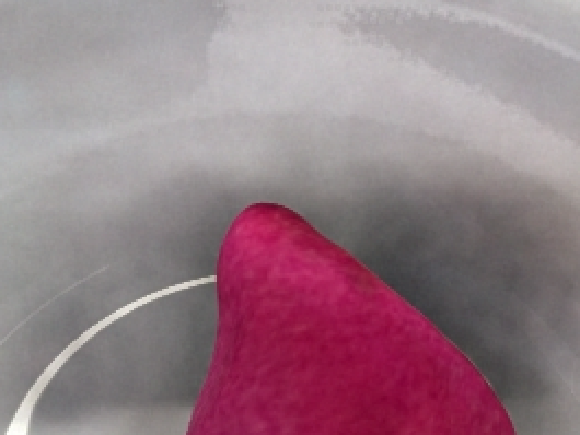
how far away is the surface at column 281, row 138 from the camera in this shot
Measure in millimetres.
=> The camera is 158 mm from the surface at column 281, row 138.
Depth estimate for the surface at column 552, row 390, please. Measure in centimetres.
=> The camera is 17.0 cm from the surface at column 552, row 390.
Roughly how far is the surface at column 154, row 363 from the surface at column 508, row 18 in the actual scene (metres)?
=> They're about 0.091 m apart.
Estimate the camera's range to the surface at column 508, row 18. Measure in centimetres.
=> Its depth is about 11.3 cm.
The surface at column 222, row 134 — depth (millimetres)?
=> Roughly 158 mm.
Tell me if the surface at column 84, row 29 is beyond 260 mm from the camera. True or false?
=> False.
